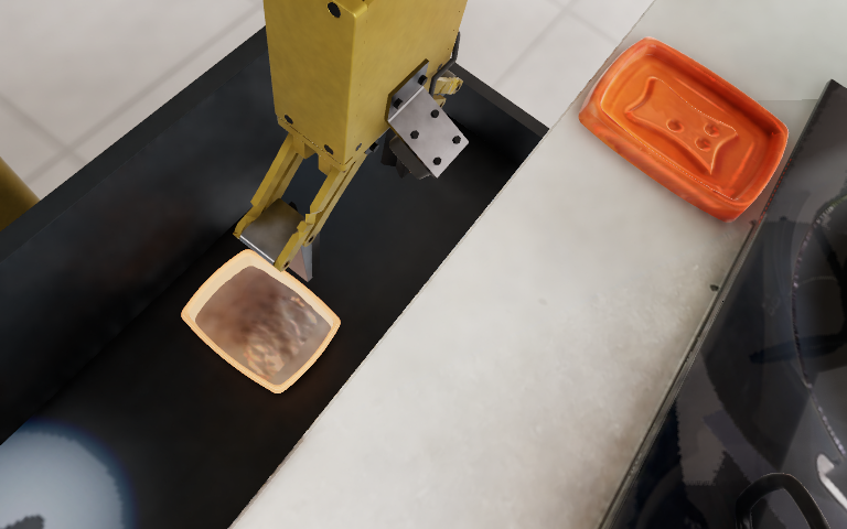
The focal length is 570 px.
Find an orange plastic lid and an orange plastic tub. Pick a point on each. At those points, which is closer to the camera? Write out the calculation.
Orange plastic lid: at (724, 146), depth ~ 32.7 cm
Orange plastic tub: at (257, 300), depth ~ 46.8 cm
Comparison: 32.7 < 46.8
Closer: orange plastic lid
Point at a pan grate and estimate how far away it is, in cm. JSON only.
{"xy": [816, 522], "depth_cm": 19.1}
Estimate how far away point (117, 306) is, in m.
0.429
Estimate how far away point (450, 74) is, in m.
0.347
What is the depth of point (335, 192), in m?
0.283
